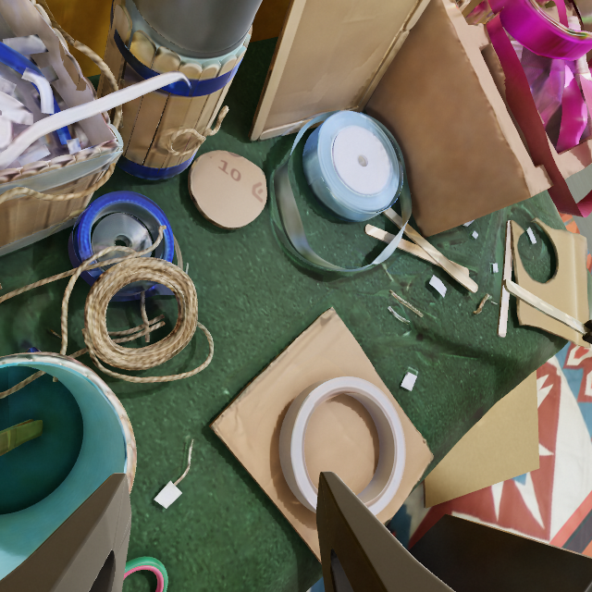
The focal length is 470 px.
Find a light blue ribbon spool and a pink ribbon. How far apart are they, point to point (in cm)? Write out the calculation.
Light blue ribbon spool: pixel (362, 165), depth: about 38.9 cm
Pink ribbon: pixel (499, 38), depth: about 34.5 cm
Offset across the image: about 12.0 cm
Depth offset = 38.9 - 34.5 = 4.4 cm
Total distance = sqrt(offset across the image^2 + depth offset^2) = sqrt(12.0^2 + 4.4^2) = 12.8 cm
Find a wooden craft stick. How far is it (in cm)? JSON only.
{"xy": [523, 296], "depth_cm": 34.8}
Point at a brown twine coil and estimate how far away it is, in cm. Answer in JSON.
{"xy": [183, 284], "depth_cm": 28.5}
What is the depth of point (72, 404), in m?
0.273
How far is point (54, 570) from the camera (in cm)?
6.7
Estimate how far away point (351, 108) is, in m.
0.404
